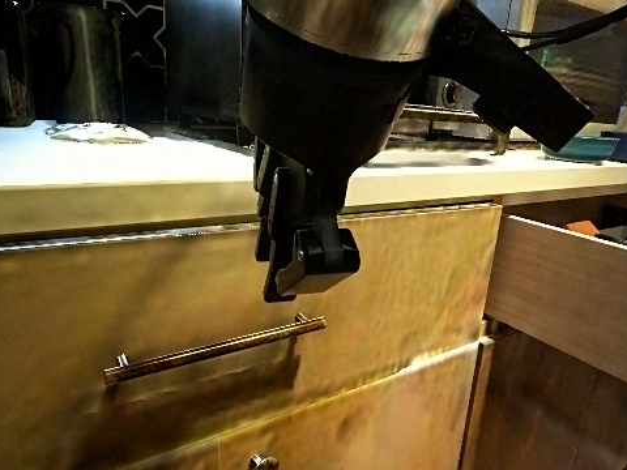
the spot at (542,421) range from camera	83.5cm
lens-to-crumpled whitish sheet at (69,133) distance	56.6cm
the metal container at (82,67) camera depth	73.6cm
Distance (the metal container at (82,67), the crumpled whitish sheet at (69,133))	23.2cm
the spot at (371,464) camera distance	59.2cm
